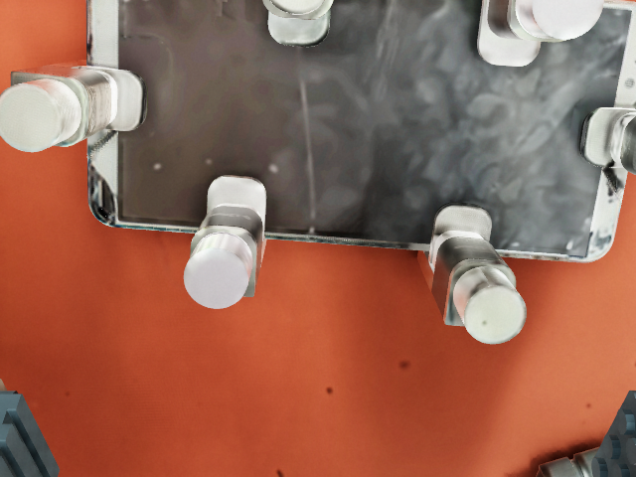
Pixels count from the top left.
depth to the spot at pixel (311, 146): 0.210 m
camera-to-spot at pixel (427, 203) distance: 0.215 m
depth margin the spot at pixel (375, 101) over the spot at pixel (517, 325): 0.035 m
